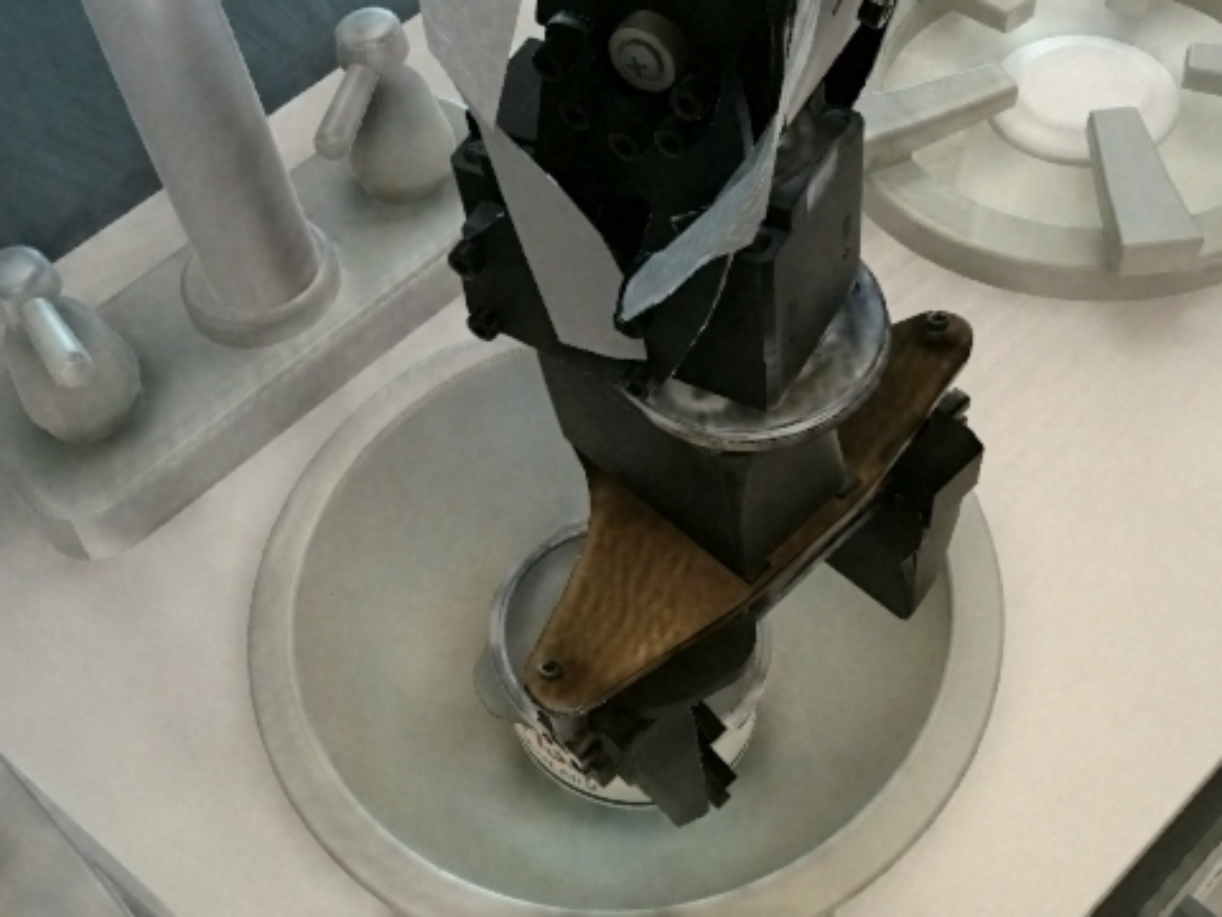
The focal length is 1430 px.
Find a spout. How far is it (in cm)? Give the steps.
Pixel: (227, 197)
Endpoints: (153, 165), (264, 116)
Span in the image = √((264 − 153)² + (165 − 116)²) = 121 px
Real span ≈ 1.8 cm
Depth = focal length × real span / span in the image = 1430 × 1.8 / 121 = 21.3 cm
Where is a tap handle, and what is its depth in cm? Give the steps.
Pixel: (390, 118)
Endpoints: (336, 39), (413, 203)
Span in the image = √((413 − 336)² + (203 − 39)²) = 181 px
Real span ≈ 4.7 cm
Depth = focal length × real span / span in the image = 1430 × 4.7 / 181 = 37.1 cm
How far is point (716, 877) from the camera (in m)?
0.312
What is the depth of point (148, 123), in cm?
21.0
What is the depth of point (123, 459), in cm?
33.3
